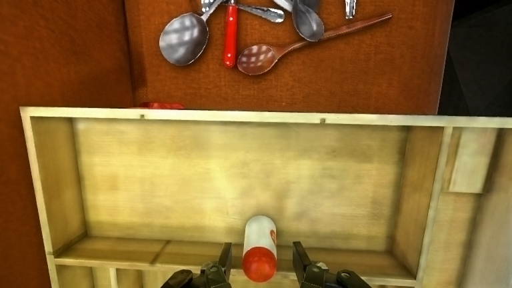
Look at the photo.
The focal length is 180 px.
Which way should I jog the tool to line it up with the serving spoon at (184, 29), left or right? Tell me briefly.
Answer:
Left.
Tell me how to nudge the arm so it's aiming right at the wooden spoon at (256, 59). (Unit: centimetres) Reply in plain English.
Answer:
0.6 cm to the left and 24.0 cm up to line up with the wooden spoon at (256, 59).
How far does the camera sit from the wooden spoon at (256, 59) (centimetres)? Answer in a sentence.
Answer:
It's roughly 28.1 cm from the lens.
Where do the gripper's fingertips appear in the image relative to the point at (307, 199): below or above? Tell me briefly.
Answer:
The gripper's fingertips appear below the point at (307, 199) in the image.
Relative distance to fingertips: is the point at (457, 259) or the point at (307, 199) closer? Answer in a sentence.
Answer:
It would be the point at (307, 199).
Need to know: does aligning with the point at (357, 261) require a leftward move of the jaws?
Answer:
No.
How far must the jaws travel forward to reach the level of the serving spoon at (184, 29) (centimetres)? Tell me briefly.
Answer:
Estimated 8.9 cm.
